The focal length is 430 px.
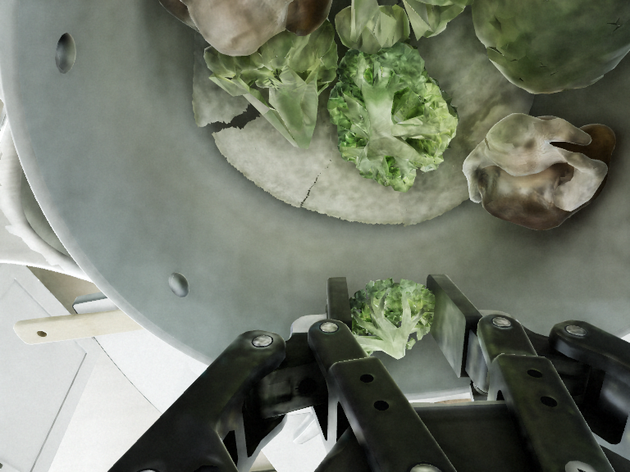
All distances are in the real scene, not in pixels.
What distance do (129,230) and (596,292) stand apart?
0.559 feet

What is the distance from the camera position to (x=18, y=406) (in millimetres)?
1296

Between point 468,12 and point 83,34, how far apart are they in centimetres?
14.8

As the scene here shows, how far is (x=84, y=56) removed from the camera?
0.403 feet

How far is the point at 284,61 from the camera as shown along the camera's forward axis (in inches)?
6.21

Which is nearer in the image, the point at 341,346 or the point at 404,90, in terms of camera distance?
the point at 341,346

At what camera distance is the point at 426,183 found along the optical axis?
22.4 cm

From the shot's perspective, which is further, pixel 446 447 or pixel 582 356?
pixel 582 356

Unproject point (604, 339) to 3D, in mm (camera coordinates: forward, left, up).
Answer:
(116, -77, -28)

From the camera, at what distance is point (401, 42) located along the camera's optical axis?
0.518ft

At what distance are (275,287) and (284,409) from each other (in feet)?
0.283

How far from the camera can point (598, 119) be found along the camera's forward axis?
18.4cm

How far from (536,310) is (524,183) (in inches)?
2.03

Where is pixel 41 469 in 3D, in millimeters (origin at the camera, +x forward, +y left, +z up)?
(1317, 829, -707)

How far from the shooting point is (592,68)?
0.500ft

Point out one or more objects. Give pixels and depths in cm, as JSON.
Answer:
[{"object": "small broccoli floret", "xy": [386, 316], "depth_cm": 16.8}, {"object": "mushroom", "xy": [522, 186], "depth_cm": 17.6}, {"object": "broccoli sprig", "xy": [316, 67], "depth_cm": 16.5}]

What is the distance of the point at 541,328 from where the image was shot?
0.560 ft

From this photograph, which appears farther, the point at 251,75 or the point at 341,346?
the point at 251,75
